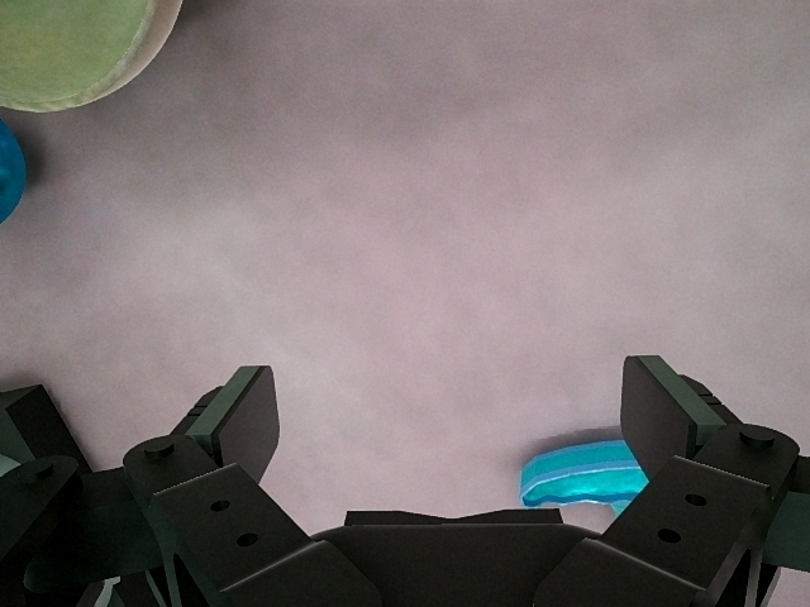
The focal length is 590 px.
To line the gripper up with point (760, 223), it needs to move 119 mm to the right.
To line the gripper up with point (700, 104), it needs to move 91 mm to the right.
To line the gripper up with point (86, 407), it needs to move 198 mm to the left.
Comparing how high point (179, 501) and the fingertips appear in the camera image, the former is lower.
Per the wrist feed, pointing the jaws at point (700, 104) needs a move up.
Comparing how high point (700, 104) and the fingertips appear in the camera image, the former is higher.
